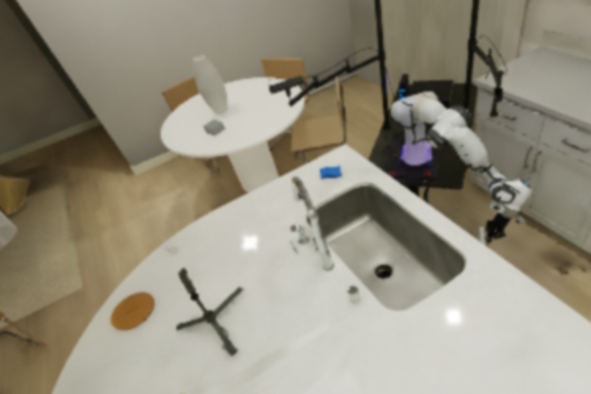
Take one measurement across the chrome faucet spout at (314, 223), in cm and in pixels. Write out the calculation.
Physical span ≈ 31.4 cm
Edges: (292, 178), (327, 249)
Span in pixels = sqrt((327 - 292)^2 + (249 - 178)^2) = 79 px
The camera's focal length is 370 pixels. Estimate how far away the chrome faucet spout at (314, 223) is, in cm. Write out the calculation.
Distance = focal length * physical span / span in pixels = 370 * 31.4 / 79 = 147.1 cm
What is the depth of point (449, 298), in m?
1.403
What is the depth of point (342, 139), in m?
3.122
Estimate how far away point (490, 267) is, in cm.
147.0
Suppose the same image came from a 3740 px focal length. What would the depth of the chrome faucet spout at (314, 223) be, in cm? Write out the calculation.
Distance = focal length * physical span / span in pixels = 3740 * 31.4 / 79 = 1486.5 cm
